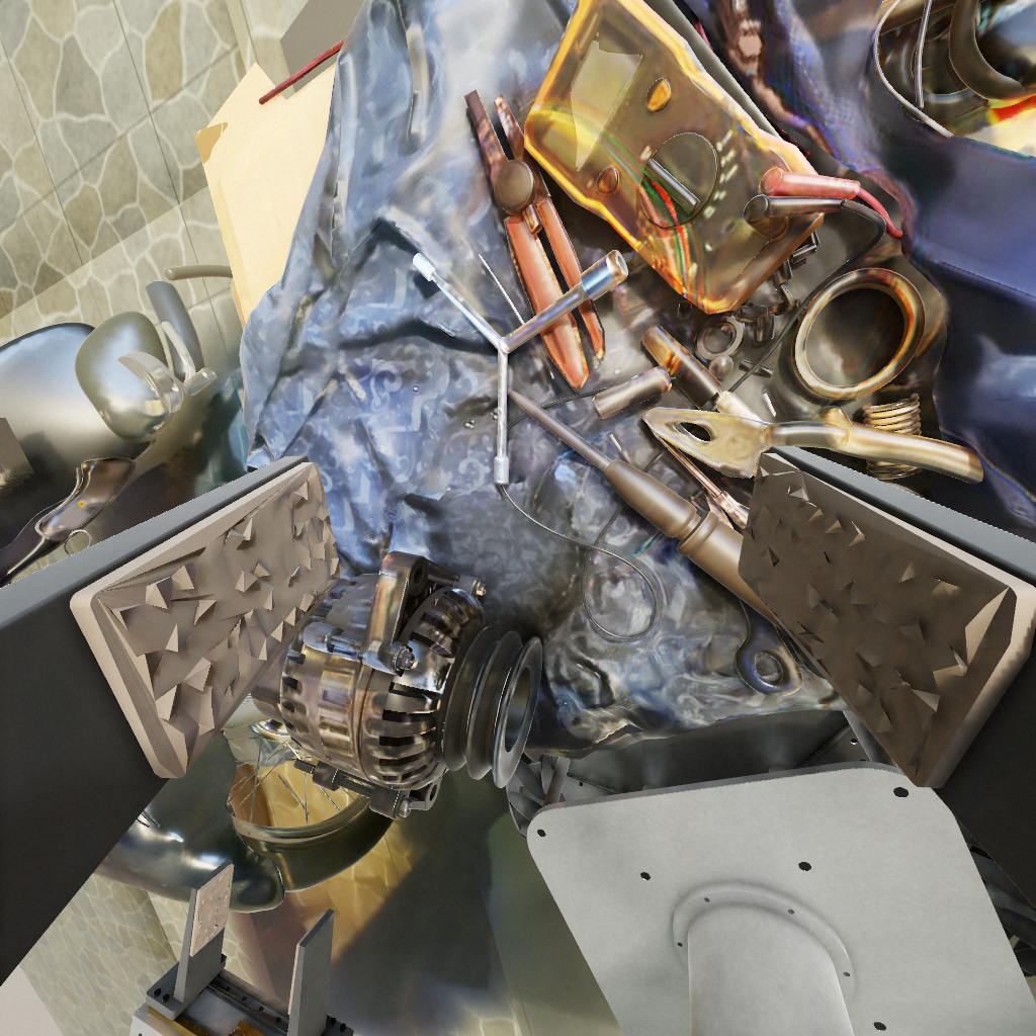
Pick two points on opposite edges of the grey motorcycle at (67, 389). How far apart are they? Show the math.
Real size ~ 27.5 cm
Opposite edges: (40, 327), (115, 497)
Size in the image = sqrt((115 - 40)**2 + (497 - 327)**2) = 186 px
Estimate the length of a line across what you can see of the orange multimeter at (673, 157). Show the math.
Real size ~ 15.6 cm
Opposite edges: (553, 57), (790, 255)
Size in the image = sqrt((790 - 553)**2 + (255 - 57)**2) = 309 px
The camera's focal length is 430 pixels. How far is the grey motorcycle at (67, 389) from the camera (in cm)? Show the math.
Distance = focal length * real size / size in the image = 430 * 27.5 / 186 = 63.6 cm
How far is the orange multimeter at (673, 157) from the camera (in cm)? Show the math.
Distance = focal length * real size / size in the image = 430 * 15.6 / 309 = 21.7 cm
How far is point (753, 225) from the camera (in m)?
0.187
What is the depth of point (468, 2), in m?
0.248
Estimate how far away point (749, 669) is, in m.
0.287
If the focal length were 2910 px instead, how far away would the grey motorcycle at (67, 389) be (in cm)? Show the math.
Distance = focal length * real size / size in the image = 2910 * 27.5 / 186 = 430.2 cm
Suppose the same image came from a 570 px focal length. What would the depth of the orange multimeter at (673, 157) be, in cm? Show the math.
Distance = focal length * real size / size in the image = 570 * 15.6 / 309 = 28.8 cm
